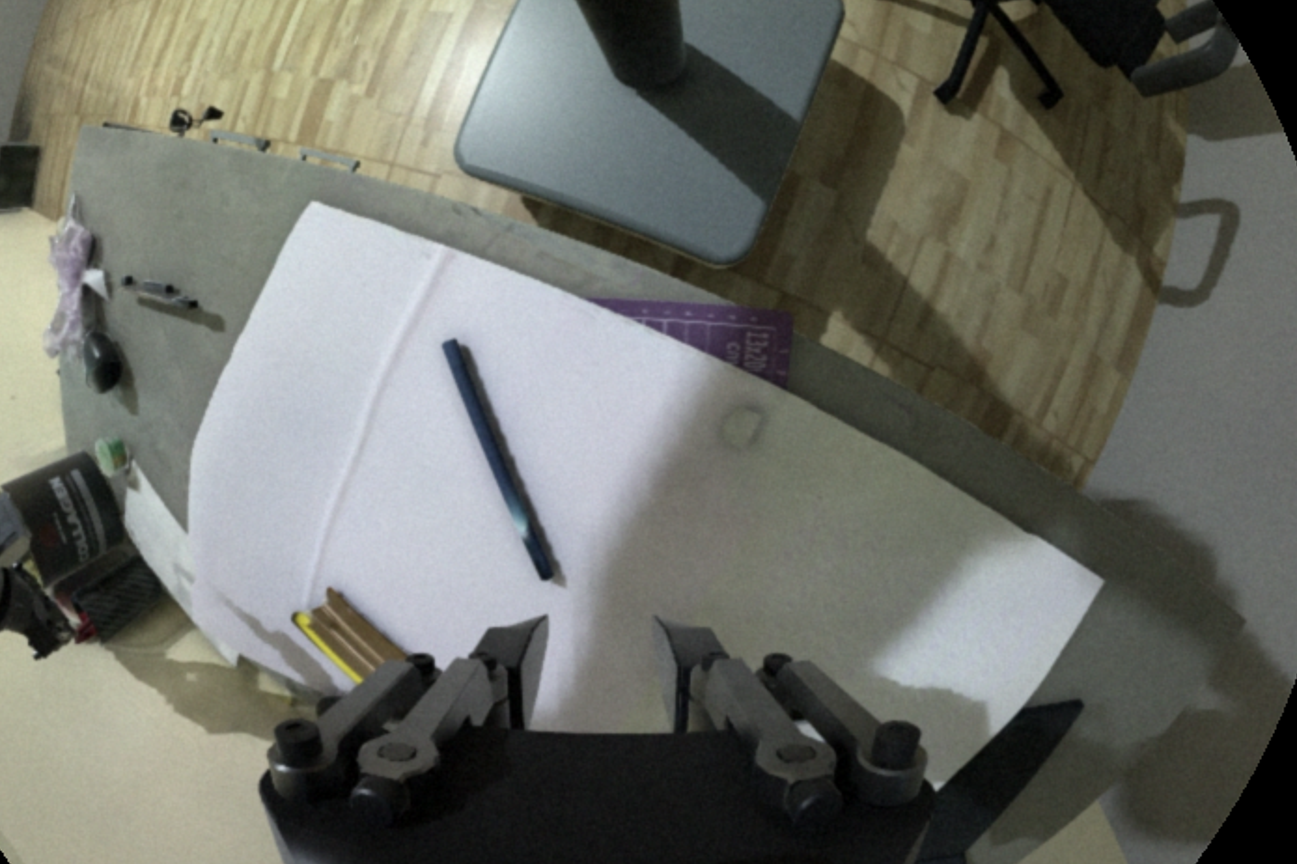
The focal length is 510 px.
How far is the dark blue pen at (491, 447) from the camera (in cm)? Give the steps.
Physical span ≈ 13.9 cm
Endpoints: (447, 341), (546, 580)
Span in pixels = sqrt((546 - 447)^2 + (580 - 341)^2) = 259 px
Distance from the camera = focal length * physical span / span in pixels = 510 * 13.9 / 259 = 27.4 cm
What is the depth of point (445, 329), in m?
0.26
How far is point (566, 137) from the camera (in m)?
0.77
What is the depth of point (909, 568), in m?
0.24
